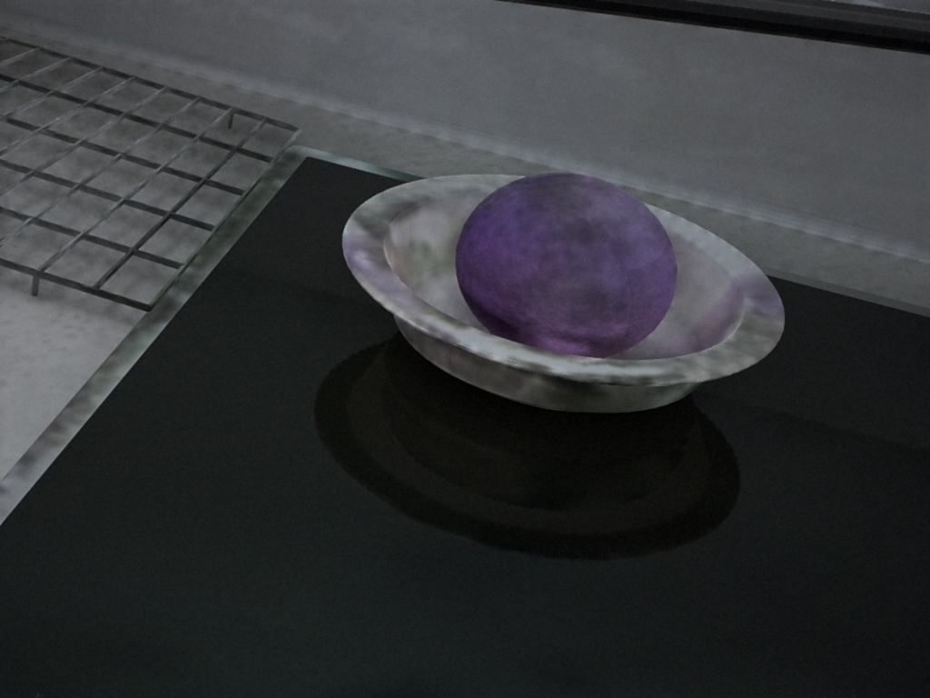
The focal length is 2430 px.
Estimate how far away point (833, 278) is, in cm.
101.6
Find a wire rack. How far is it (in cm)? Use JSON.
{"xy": [53, 226], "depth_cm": 90.6}
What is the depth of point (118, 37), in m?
1.094
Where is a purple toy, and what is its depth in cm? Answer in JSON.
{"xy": [613, 291], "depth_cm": 84.8}
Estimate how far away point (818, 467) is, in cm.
85.7
